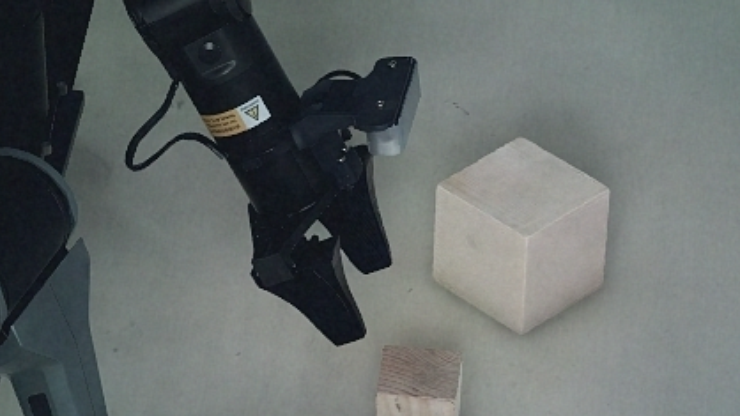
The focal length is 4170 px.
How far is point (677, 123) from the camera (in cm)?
288.6
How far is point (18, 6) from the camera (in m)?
2.72
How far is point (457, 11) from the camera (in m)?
2.99
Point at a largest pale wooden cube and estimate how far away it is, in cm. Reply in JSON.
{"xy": [537, 232], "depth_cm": 264.6}
